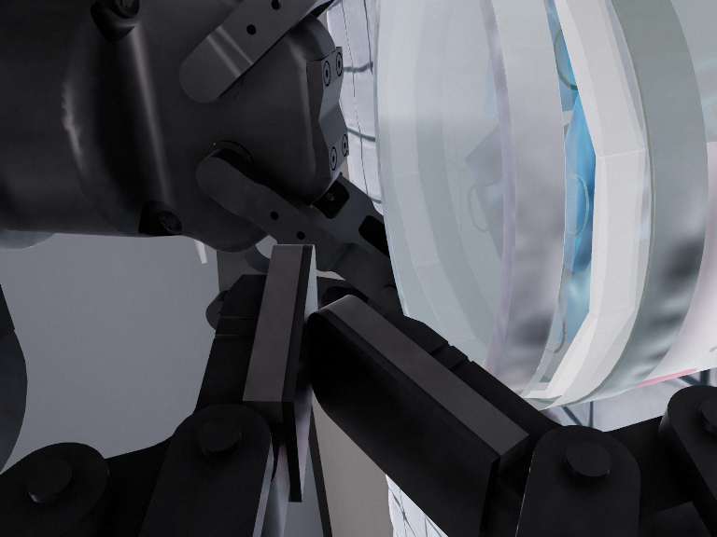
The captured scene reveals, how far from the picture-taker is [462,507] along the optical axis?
93 mm

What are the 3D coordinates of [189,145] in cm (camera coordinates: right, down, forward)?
(-4.7, -3.4, 19.8)

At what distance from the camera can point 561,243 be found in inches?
3.99

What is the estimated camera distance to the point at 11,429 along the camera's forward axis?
0.293 metres

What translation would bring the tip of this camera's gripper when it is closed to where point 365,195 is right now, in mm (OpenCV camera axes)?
(9, -30, 100)

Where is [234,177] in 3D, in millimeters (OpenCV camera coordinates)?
(-33, -24, 189)

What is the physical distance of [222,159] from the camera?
0.188 meters

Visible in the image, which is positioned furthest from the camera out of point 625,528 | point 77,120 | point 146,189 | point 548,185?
point 146,189

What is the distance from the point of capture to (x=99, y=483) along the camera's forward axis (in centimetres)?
8.0

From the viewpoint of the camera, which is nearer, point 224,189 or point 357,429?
point 357,429

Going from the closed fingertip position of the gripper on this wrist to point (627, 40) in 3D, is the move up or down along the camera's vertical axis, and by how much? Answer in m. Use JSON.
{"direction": "up", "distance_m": 0.039}

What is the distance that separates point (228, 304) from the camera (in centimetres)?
11.2

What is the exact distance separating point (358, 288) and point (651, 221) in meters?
0.113

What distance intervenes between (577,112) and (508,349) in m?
0.053

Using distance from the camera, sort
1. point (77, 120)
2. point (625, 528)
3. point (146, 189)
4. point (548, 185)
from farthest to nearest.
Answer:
point (146, 189)
point (77, 120)
point (548, 185)
point (625, 528)

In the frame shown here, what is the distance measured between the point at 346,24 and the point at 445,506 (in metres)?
0.352

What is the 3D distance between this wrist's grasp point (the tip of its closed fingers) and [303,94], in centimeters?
8.1

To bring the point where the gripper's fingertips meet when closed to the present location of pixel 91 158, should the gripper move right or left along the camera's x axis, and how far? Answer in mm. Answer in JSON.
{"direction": "left", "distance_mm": 61}

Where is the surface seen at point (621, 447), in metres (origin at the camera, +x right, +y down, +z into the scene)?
(0.031, 0.021, 0.084)

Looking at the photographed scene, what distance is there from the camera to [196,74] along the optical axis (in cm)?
17.8

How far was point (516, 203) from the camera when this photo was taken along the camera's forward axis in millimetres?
98

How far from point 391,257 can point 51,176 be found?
9.1 centimetres

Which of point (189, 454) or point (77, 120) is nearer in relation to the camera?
point (189, 454)

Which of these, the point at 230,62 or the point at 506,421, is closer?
the point at 506,421

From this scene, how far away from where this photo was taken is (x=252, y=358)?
9.7 cm
